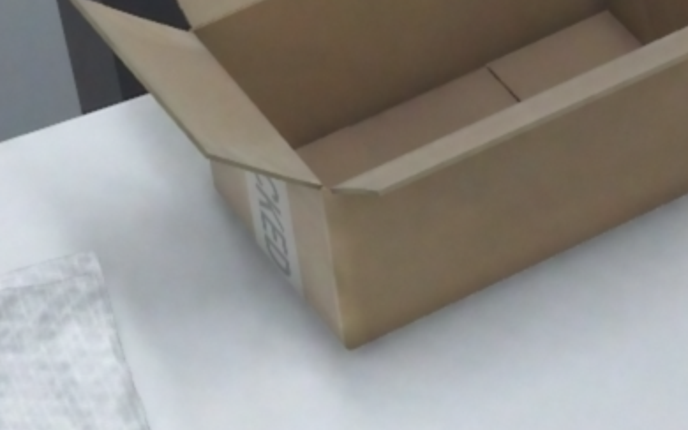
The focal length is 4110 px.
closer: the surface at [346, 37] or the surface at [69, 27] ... The surface at [346, 37].
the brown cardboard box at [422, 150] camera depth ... 1.82 meters.
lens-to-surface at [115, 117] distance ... 2.04 meters.
